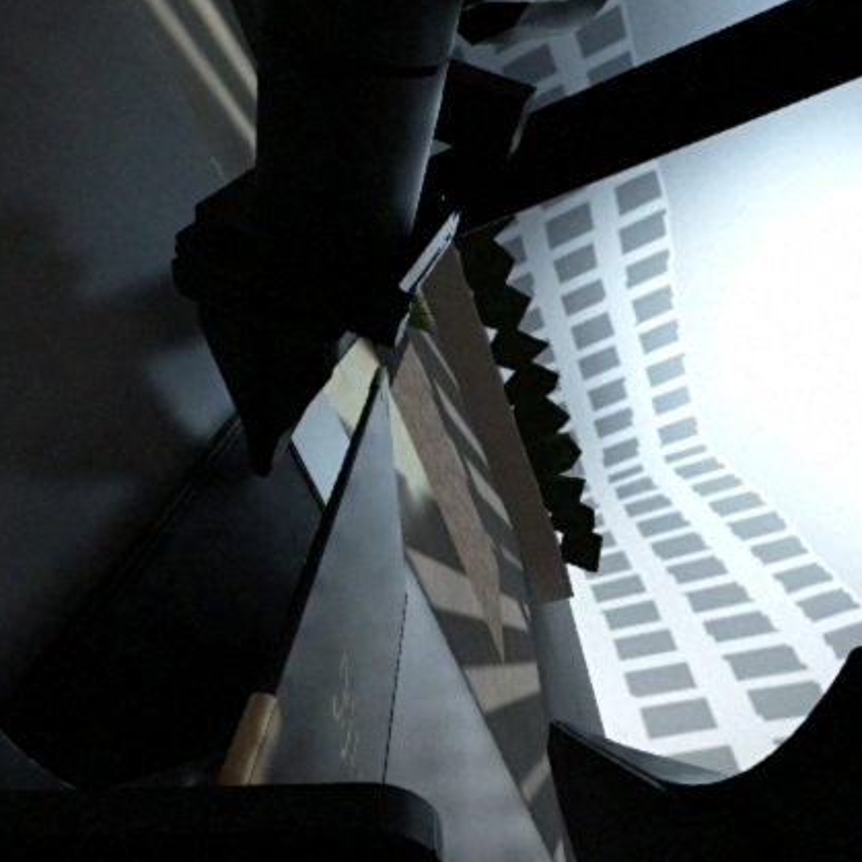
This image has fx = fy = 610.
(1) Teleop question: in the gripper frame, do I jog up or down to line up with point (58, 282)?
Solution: up
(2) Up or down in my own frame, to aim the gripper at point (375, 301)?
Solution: up
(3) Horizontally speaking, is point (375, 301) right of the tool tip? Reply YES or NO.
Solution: NO
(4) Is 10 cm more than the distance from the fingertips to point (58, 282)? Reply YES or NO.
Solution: NO
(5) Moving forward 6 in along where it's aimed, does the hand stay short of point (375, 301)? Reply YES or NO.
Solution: NO
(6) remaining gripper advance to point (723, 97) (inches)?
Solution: 10.0
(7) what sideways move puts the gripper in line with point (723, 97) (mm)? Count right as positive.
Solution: 162
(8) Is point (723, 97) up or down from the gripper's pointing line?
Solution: up
